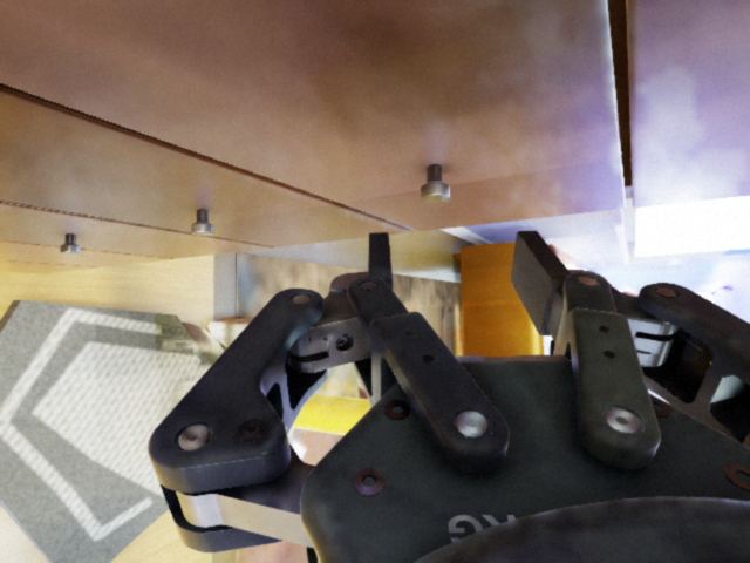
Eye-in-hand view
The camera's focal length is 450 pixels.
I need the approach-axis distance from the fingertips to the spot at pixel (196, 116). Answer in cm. 2.6
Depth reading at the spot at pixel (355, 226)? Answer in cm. 40.1
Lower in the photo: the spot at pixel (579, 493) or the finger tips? the spot at pixel (579, 493)
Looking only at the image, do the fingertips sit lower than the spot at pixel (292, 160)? yes
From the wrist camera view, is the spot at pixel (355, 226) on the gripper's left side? yes
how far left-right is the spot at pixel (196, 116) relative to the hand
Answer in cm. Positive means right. -9.6
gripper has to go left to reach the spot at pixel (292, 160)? yes
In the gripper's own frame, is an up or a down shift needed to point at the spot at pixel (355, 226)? down
